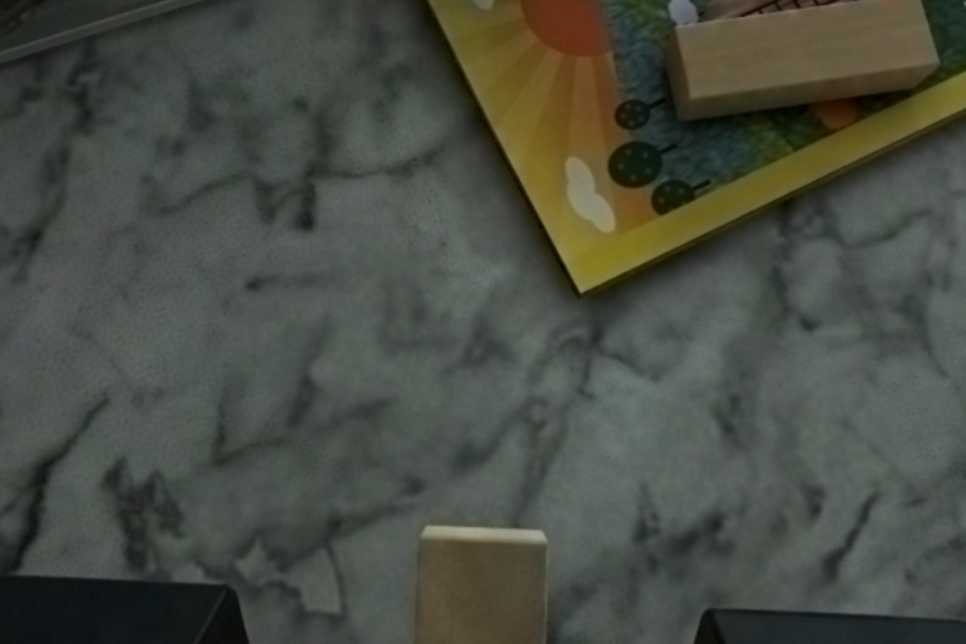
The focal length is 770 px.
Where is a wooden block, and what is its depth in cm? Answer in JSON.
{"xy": [791, 76], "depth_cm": 22.6}
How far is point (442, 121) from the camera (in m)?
0.250
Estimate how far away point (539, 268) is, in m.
0.239
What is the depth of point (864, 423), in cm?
22.9
